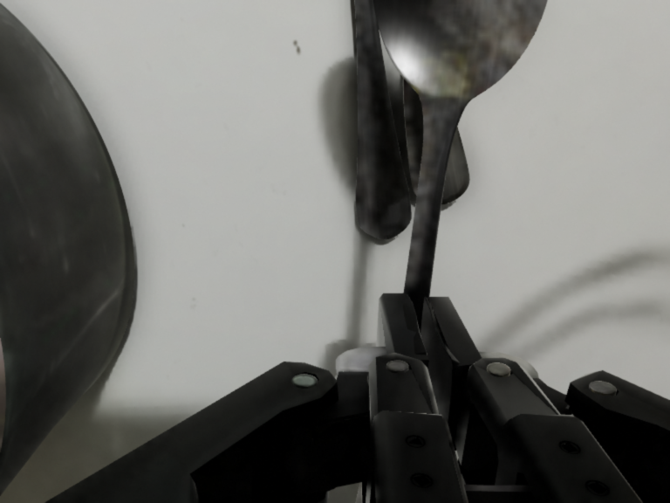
If I drew a straight line from point [118, 225] to point [577, 67], how long would it be, in millimeters? Answer in a sentence. The actual distance between point [118, 225] and point [577, 67] is close to 158 mm.
Check whether the distance from the camera to the large spoon at [472, 54] is below 300 mm. yes
Looking at this photo, is point [363, 385] or point [577, 67] farther from where the picture was taken? Answer in a sentence. Of point [363, 385] and point [577, 67], the one farther from the camera is point [577, 67].
Estimate depth: point [105, 403]. Report lengths in millimeters. Answer in a sentence. Point [105, 403] has a depth from the camera of 251 mm.
